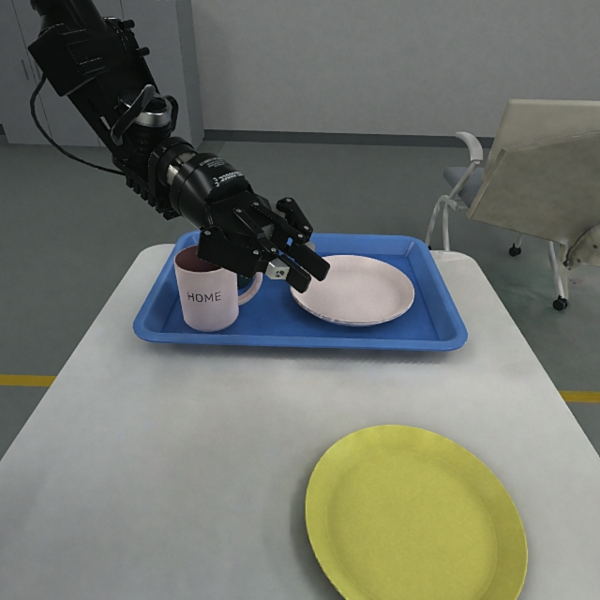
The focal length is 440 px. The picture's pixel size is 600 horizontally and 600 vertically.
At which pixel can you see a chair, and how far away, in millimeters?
(541,141), 1561 millimeters

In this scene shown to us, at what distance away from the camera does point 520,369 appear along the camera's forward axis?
55.2cm

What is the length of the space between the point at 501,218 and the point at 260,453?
1.565m

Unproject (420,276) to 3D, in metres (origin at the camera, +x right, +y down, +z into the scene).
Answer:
(0.195, -0.039, 0.709)

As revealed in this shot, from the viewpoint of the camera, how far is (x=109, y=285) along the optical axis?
205.2 cm

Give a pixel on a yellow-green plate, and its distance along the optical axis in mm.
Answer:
(419, 532), 374 mm

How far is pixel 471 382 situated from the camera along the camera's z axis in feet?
1.745

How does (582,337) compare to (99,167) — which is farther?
(582,337)

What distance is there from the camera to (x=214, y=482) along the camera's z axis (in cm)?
41.5

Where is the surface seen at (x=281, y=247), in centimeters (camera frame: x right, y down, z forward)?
(-1.9, -5.5, 45.1)

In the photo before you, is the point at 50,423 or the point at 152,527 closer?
the point at 152,527

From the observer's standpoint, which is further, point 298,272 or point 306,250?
point 306,250

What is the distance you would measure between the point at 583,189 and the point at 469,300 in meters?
1.303

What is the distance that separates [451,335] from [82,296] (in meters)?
1.831

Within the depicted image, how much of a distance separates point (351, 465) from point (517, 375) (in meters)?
0.258

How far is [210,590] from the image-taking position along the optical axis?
339mm

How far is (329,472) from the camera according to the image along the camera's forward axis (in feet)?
1.354

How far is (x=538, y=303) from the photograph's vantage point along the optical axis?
2.009 meters

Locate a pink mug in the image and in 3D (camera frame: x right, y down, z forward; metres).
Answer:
(214, 304), at (-0.112, 0.005, 0.569)

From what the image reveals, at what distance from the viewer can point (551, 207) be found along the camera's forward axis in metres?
1.666
